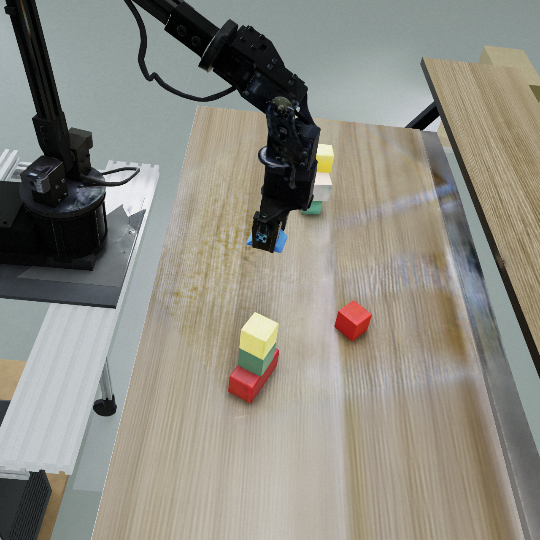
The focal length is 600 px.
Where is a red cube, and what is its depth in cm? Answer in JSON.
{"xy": [352, 328], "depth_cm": 70.4}
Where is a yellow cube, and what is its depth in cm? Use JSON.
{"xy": [260, 328], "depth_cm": 60.0}
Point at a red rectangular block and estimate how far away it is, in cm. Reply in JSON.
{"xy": [245, 381], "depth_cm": 62.7}
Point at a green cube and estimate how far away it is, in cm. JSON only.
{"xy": [250, 360], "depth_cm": 62.3}
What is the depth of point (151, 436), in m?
0.60
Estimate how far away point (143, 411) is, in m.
0.62
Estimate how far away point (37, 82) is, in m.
0.62
